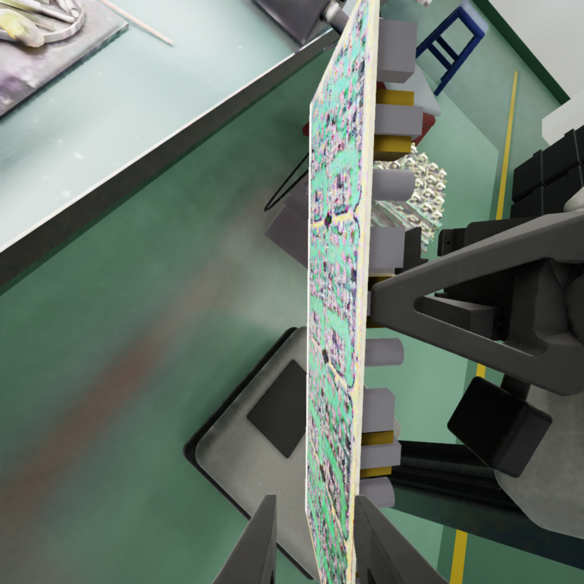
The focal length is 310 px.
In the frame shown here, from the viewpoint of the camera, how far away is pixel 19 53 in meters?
0.186

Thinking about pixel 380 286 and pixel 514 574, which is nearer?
pixel 380 286

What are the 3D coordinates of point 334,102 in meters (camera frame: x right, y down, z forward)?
(0.019, -0.086, 0.139)

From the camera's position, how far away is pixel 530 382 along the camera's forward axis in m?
0.114

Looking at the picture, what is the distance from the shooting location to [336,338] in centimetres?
14.4

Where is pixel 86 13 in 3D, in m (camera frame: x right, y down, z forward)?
(-0.147, -0.199, 0.220)

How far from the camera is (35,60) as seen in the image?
0.189m

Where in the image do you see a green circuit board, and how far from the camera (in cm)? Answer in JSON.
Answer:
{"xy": [339, 407], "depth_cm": 14.1}

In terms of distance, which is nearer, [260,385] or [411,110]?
[411,110]

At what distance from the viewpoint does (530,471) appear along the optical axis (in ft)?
1.056

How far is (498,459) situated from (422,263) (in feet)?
0.406

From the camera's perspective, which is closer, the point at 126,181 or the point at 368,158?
the point at 368,158

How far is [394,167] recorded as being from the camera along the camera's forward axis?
3.198 feet

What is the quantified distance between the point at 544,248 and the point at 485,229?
0.055 metres

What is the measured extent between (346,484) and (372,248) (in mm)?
102

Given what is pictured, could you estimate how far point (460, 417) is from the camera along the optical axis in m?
0.199

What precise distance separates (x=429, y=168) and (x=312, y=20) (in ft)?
3.004

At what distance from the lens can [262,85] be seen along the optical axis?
31.8cm
